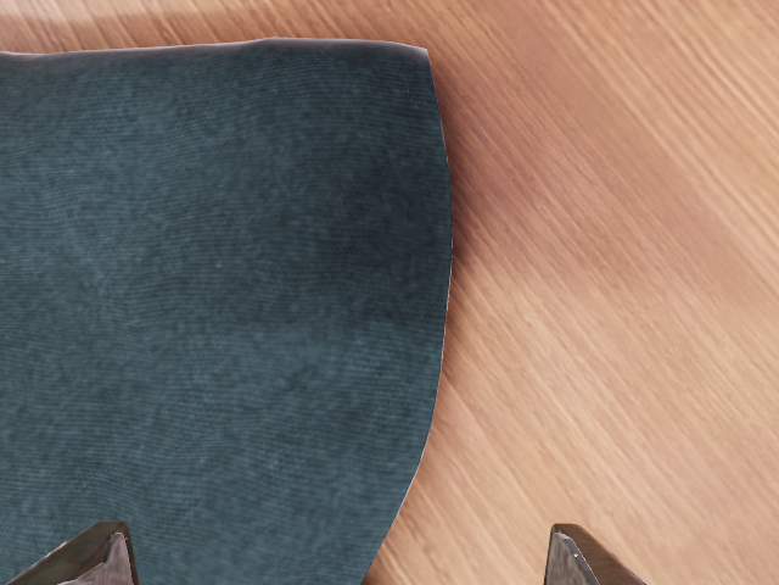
* **estimated depth of point x=233, y=416:** 14.2 centimetres
* **point x=233, y=416 L/R of the fingertips:** Left
* **point x=694, y=235 sideways distance from gripper:** 7.3 centimetres to the right
